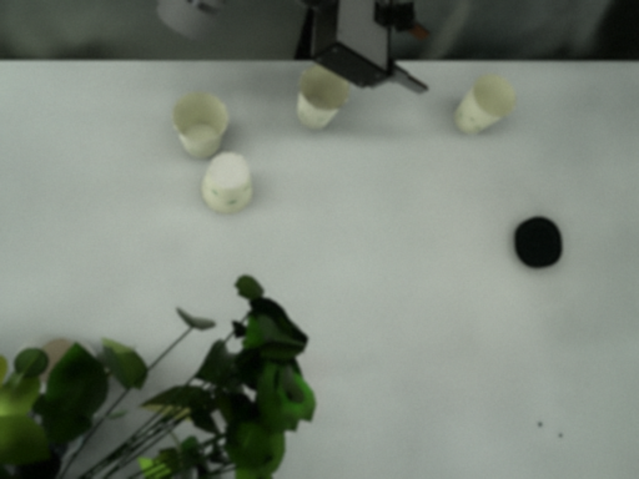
Q: Camera distance of the short black cylinder @ (543, 245)? Measure in meters.
A: 0.813
Q: The green potted plant @ (278, 377) — depth? Measure in meters.
A: 0.505
Q: how far away is the green potted plant @ (278, 377) from the paper cup @ (471, 116)
Measure in meters.
A: 0.530
Q: For the log: distance between the short black cylinder @ (543, 245) and the spot at pixel (122, 260)? Measure in meters.
A: 0.630
Q: For the log: distance between the spot at pixel (533, 352) and the spot at pixel (61, 371)? Measure in meters.
A: 0.654
Q: Where along the depth axis is the paper cup @ (471, 116), counting from the camera? Measure in meters.
A: 0.814
Q: quick q: the spot at pixel (607, 301) farther from cam than the spot at pixel (373, 20)? Write 1 for yes and 0 for no.
A: 1
